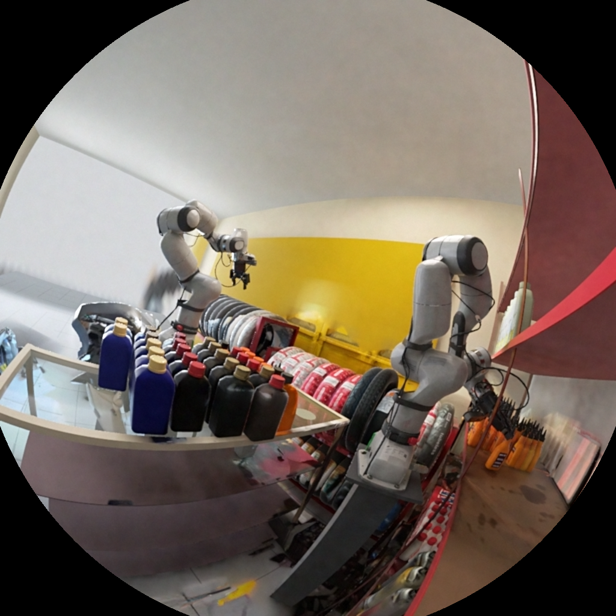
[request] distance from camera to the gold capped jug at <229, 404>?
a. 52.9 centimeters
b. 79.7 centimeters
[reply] a
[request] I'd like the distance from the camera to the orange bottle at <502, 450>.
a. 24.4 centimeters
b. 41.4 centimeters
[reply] b
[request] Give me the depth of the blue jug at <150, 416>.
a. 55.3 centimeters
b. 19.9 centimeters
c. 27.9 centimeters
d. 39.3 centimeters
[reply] d
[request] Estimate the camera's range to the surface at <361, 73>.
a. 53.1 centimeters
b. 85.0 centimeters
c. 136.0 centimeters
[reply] b
